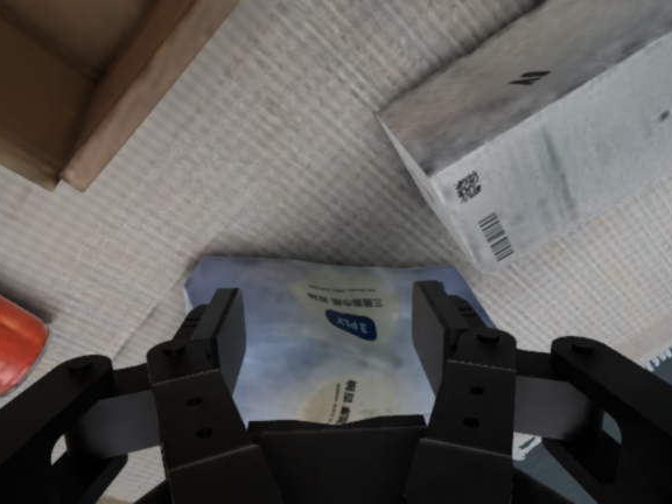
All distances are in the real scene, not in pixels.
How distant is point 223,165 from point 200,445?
0.920ft

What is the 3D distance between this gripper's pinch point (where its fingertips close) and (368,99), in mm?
213

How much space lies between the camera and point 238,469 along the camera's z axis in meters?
0.064

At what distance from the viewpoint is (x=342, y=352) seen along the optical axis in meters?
0.320

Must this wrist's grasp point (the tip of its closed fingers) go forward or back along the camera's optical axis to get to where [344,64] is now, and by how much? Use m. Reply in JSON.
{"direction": "forward", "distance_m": 0.159}

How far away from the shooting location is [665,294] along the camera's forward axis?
50.7 centimetres

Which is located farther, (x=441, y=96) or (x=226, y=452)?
(x=441, y=96)

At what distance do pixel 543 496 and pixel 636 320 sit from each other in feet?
1.744

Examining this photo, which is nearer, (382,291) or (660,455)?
(660,455)

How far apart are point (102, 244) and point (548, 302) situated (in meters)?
0.390

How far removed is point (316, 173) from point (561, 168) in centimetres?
15.7

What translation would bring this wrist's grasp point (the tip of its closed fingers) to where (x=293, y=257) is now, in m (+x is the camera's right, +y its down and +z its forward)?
(-0.031, -0.016, 0.233)

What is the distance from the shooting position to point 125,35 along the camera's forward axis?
0.904 ft

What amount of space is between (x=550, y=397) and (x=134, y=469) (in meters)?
0.493

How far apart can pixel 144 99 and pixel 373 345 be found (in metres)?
0.211

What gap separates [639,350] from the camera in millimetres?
553

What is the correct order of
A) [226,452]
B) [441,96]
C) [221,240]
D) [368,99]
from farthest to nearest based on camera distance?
[221,240]
[368,99]
[441,96]
[226,452]

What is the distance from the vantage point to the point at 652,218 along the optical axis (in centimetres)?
44.4

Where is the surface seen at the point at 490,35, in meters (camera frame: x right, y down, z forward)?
(0.098, -0.138, 0.322)

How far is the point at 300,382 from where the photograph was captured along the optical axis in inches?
12.81

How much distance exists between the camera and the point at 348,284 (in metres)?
0.379

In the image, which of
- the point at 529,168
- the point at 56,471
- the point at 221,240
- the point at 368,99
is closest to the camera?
the point at 56,471

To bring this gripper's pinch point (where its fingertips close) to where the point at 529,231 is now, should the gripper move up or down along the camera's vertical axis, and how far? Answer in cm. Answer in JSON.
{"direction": "up", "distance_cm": 3.2}

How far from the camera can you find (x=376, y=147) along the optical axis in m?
0.350

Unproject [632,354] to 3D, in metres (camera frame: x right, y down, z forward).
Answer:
(0.323, 0.111, 0.554)

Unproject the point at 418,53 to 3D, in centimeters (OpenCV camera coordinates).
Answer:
(5.2, -12.6, 31.9)

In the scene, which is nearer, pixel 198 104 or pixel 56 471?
pixel 56 471
